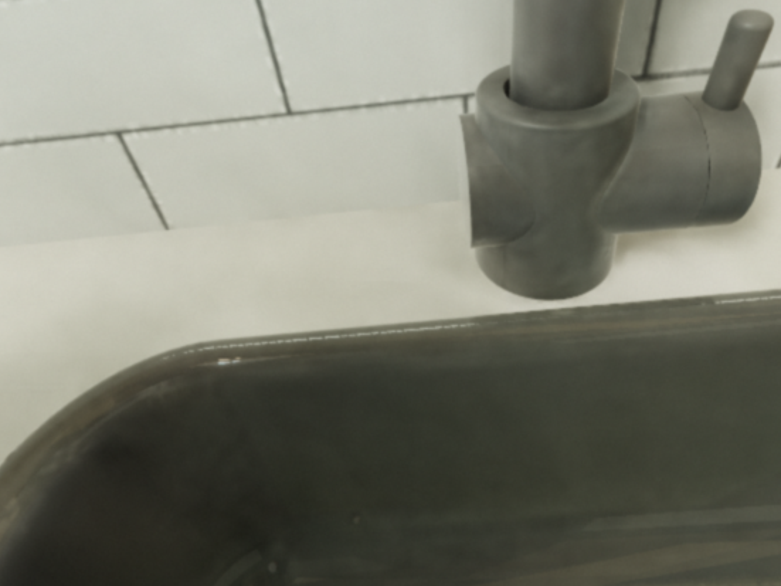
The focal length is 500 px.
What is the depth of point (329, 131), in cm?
14.4
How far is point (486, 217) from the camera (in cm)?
10.9
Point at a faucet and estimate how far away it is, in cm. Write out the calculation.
Location: (574, 197)
Endpoints: (459, 182), (708, 182)
Size in the image = 708 − 459 = 249 px
Actual size ≈ 5.2 cm
Depth = focal length × actual size ÷ size in the image = 500 × 5.2 ÷ 249 = 10.4 cm
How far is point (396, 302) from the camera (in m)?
0.129
